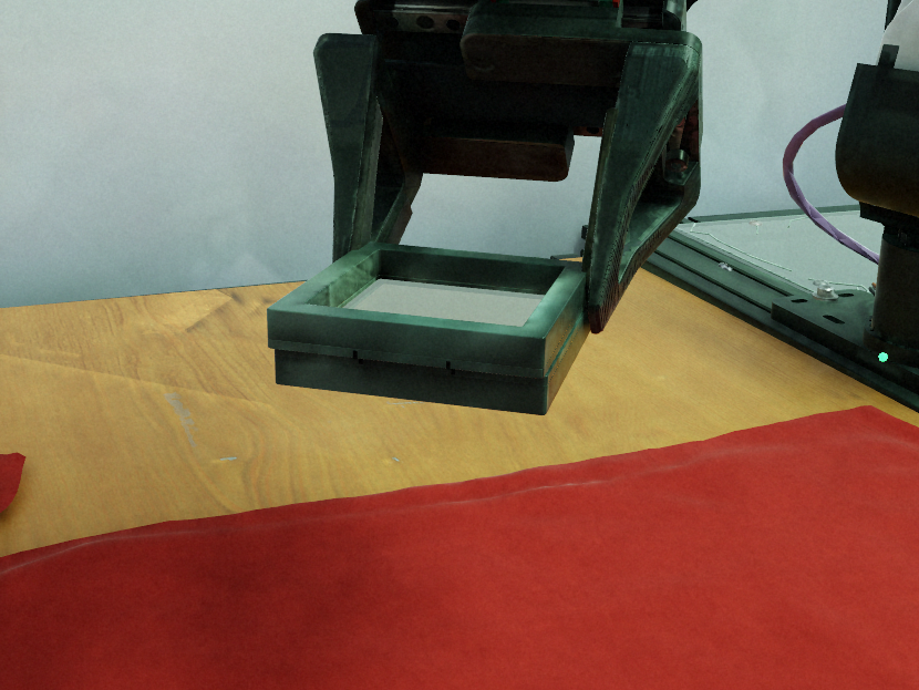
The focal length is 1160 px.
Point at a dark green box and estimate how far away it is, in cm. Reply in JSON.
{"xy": [394, 335], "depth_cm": 27.3}
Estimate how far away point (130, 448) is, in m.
0.487
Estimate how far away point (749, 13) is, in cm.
88.6
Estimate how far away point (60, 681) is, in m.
0.331
